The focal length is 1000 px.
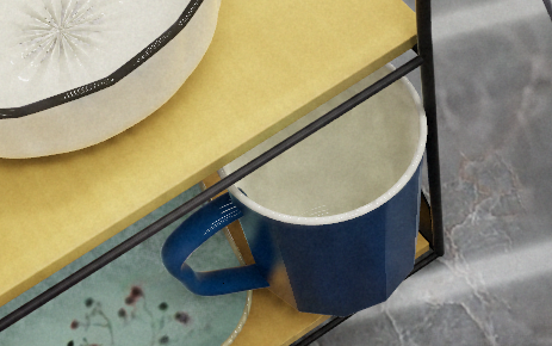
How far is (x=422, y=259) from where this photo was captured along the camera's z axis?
0.49 metres

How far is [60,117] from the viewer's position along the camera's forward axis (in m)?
0.31

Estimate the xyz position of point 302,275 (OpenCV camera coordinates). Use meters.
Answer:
(0.011, 0.042, 0.412)

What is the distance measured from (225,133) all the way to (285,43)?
0.143ft

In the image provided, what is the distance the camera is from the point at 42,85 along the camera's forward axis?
36.1 centimetres

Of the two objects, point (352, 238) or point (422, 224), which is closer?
point (352, 238)

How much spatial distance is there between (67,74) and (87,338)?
0.519 feet

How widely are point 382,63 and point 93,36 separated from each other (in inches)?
4.22

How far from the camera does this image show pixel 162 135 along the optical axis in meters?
0.35

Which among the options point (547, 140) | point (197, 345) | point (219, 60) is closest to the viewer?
point (219, 60)

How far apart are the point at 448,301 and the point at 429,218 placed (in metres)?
0.04

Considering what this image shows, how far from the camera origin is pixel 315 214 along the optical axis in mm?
492

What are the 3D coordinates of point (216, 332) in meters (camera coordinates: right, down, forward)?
(-0.027, 0.072, 0.449)

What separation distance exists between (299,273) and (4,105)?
0.14 metres

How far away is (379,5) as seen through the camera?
0.37m

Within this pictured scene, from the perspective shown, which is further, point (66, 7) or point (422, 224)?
point (422, 224)

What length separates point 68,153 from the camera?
351mm

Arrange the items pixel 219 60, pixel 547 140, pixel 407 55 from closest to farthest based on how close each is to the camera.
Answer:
pixel 219 60
pixel 547 140
pixel 407 55

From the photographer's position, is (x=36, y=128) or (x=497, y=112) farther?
(x=497, y=112)

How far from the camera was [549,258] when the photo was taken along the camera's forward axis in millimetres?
489

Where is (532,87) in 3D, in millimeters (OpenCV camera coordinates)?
(139, -46, 544)

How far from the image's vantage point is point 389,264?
0.42 meters

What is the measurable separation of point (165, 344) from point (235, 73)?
15.8 cm
